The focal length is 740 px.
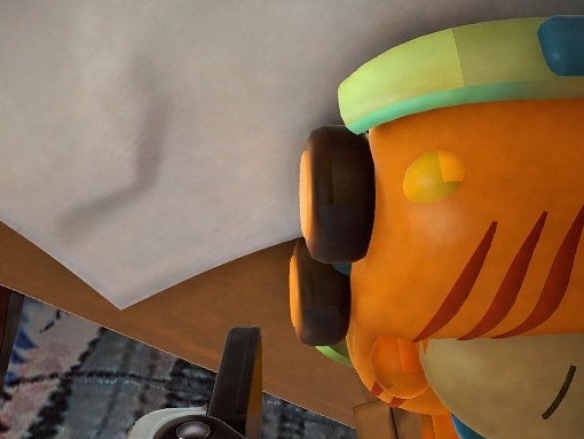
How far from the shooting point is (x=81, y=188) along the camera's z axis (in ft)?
0.537

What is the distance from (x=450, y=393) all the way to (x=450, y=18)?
6.8 cm

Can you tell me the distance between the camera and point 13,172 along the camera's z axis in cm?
15.8

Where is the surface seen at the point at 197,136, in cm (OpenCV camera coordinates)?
(-2.0, -1.7, 15.5)

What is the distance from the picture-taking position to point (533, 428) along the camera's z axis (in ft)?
0.435

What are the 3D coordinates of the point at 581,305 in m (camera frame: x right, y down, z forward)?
(0.048, 0.014, 0.123)

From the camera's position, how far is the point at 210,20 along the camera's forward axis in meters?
0.130

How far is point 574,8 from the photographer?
126mm

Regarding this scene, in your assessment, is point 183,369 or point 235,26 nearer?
point 235,26

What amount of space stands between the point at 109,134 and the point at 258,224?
0.043m

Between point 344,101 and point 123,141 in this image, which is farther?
point 123,141

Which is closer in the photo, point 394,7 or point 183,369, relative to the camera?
point 394,7

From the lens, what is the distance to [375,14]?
130mm

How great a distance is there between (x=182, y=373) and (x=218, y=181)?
1.141m

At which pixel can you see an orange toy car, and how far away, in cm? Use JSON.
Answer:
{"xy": [531, 287], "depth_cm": 12.0}

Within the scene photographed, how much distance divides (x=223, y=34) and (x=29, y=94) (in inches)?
1.57

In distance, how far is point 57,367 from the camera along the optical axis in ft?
3.508

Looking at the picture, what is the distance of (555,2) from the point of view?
0.413ft
